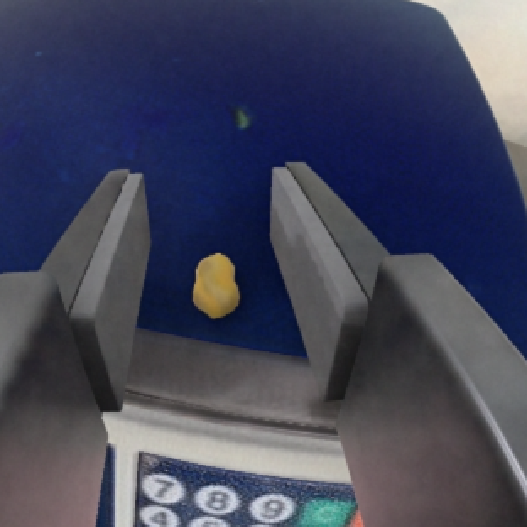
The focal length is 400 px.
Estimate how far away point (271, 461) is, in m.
0.103
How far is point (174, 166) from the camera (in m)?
0.114
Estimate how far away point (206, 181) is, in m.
0.111
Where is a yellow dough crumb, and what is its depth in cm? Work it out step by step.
Location: (210, 289)
Opposite edges: (216, 255), (216, 317)
Apparent size = 317 - 255 = 62 px
True size ≈ 1.5 cm
Distance = focal length · true size / apparent size = 400 · 1.5 / 62 = 9.7 cm
